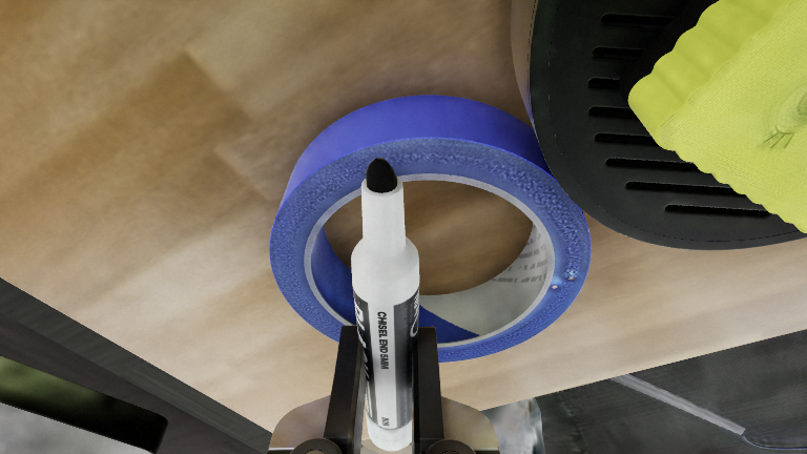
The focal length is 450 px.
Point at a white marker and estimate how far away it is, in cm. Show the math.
Position in the image: (376, 305)
Edges: (355, 304), (419, 304)
Apparent size = 419 − 355 = 64 px
Real size ≈ 1.6 cm
Depth = focal length × real size / apparent size = 450 × 1.6 / 64 = 11.2 cm
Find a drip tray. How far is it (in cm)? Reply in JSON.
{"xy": [532, 76], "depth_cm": 9.7}
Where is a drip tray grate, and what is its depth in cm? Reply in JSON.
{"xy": [578, 127], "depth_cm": 10.5}
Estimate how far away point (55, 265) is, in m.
0.189
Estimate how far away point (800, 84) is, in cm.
7.5
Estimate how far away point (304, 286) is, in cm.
15.5
